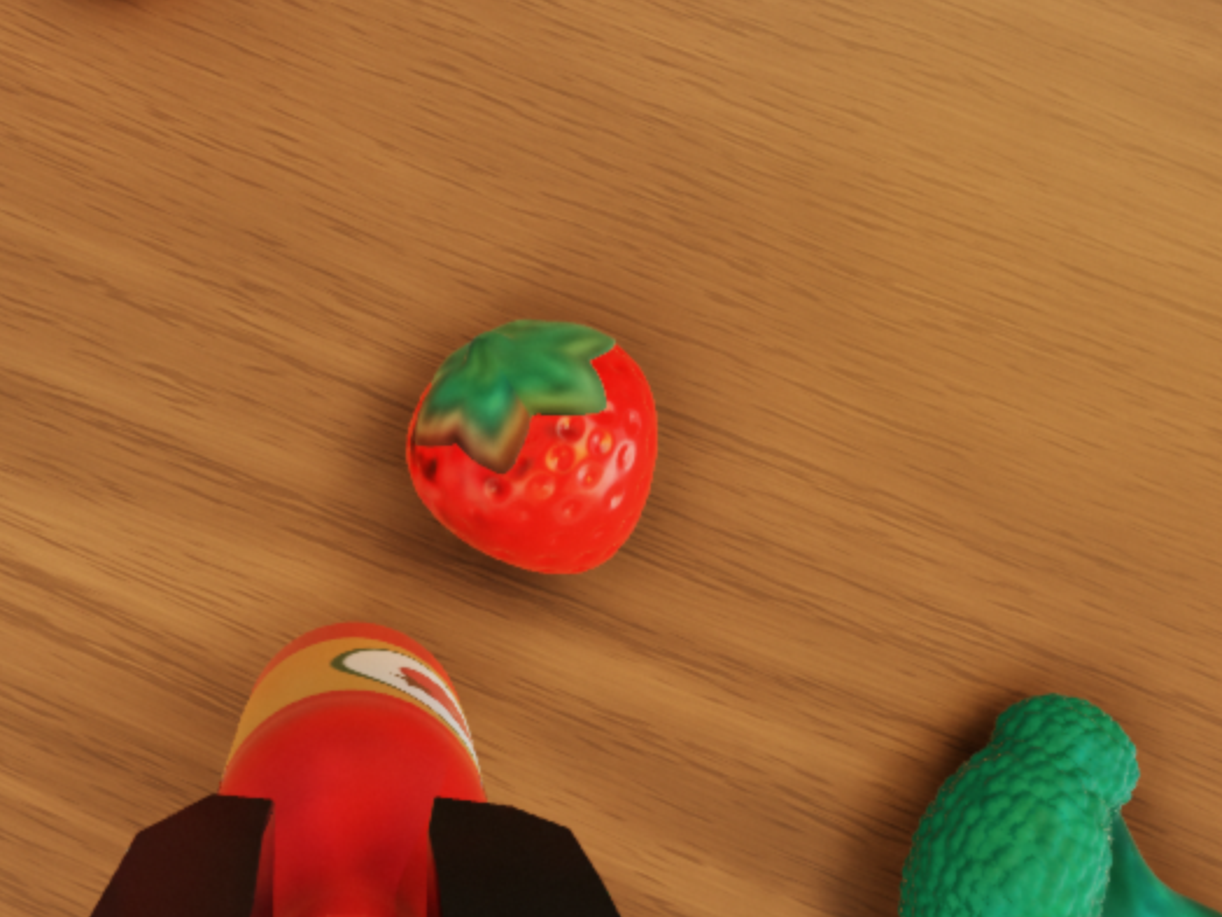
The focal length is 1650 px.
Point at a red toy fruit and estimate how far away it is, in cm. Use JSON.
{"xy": [488, 430], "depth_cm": 23.5}
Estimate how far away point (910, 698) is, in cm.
27.2
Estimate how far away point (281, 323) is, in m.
0.273
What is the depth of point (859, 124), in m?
0.273
